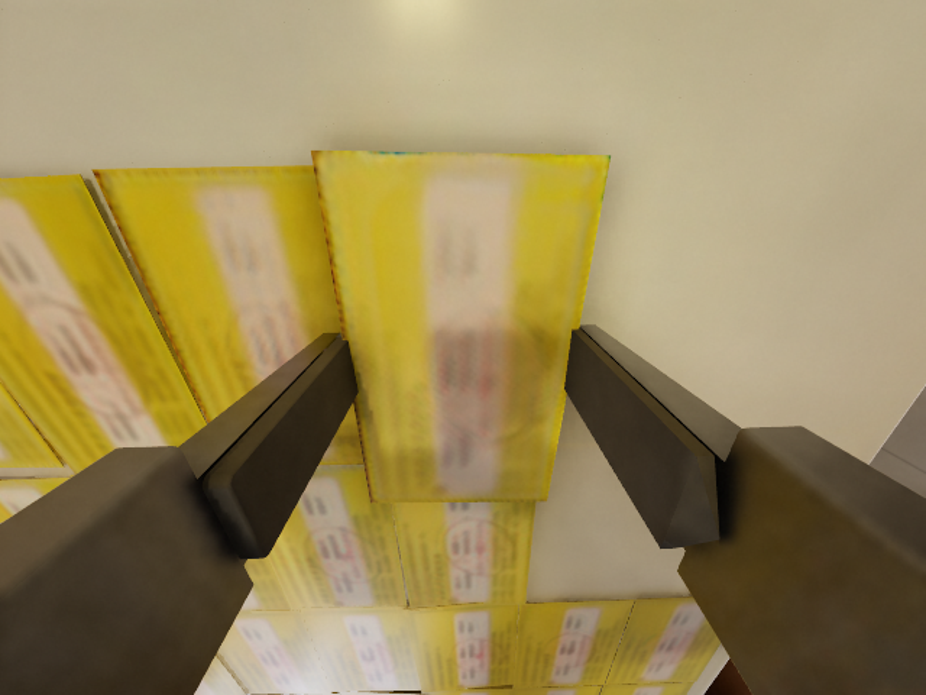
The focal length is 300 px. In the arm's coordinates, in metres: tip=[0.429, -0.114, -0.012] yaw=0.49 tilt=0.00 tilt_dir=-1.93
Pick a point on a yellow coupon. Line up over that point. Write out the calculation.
Yellow coupon: at (549, 650)
Spot straight below the gripper: (460, 337)
Offset right in the image ≈ 0.043 m
Offset up in the image ≈ -0.184 m
Image right, in the arm's axes = (cos(yaw), sin(yaw)) = (cos(0.49), sin(0.49)) = (0.882, 0.471)
Image up, in the arm's axes = (-sin(yaw), cos(yaw)) = (-0.471, 0.882)
Move = offset right × image right + offset up × image up = 0.043 × (0.882, 0.471) + (-0.184) × (-0.471, 0.882) = (0.125, -0.142) m
Target = tip + move = (0.429, -0.114) + (0.125, -0.142) = (0.554, -0.256) m
Length of the move = √(0.125² + (-0.142)²) = 0.189 m
Lined up to begin with (within 0.02 m)? 0.189 ≥ 0.02, so no
